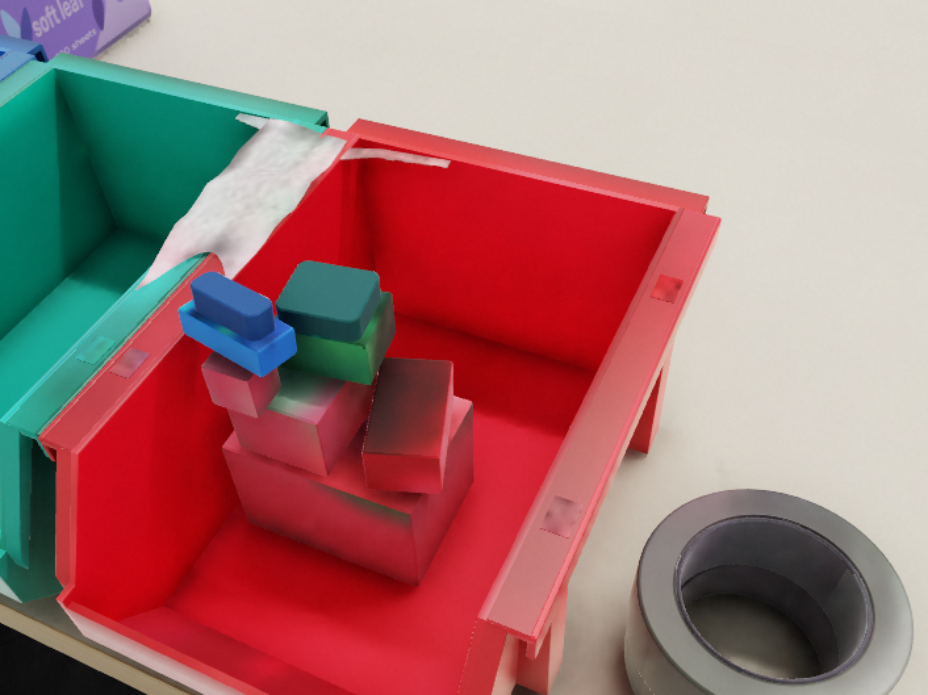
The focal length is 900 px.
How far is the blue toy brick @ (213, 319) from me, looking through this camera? about 212 millimetres
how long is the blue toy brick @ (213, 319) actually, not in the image about 28 millimetres
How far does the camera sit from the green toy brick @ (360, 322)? about 214 millimetres
